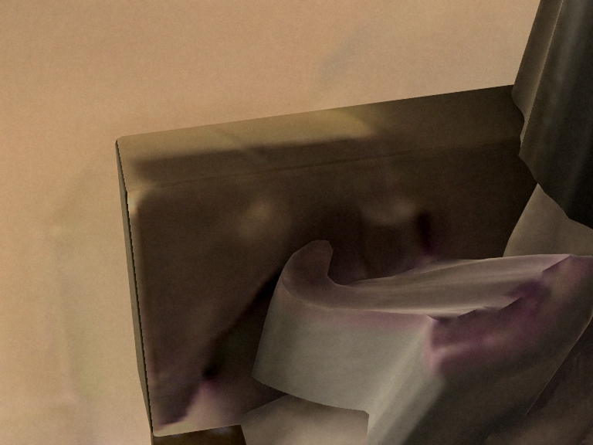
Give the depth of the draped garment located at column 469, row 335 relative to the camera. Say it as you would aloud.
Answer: Forty-five centimetres.
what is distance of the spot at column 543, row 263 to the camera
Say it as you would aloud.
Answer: Forty-seven centimetres.
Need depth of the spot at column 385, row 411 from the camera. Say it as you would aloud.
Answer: Forty-seven centimetres.
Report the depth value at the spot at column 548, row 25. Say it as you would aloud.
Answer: Fifty-three centimetres.
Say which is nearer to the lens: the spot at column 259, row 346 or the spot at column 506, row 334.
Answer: The spot at column 506, row 334.
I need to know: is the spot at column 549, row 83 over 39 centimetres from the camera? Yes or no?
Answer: Yes.
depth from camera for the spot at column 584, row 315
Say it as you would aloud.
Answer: Forty-six centimetres.
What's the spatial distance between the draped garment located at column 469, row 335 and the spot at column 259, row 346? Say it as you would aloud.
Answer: Eleven centimetres.
